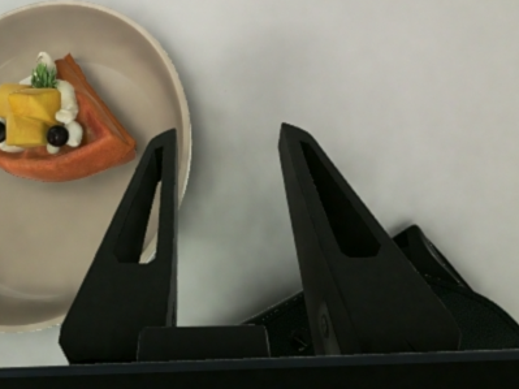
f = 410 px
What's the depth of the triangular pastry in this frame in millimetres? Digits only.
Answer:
226
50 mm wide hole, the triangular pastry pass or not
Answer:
no
